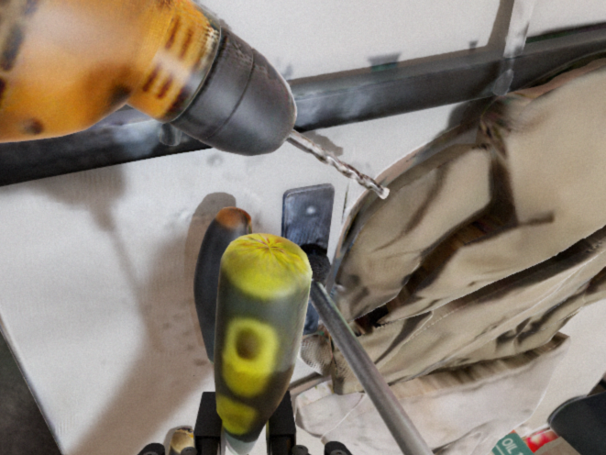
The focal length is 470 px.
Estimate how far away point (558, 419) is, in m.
0.597
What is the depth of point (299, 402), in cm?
38.6
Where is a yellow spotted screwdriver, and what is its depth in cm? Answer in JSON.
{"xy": [264, 286], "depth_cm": 9.4}
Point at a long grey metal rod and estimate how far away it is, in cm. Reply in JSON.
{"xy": [409, 444], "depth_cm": 21.3}
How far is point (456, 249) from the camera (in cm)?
27.0
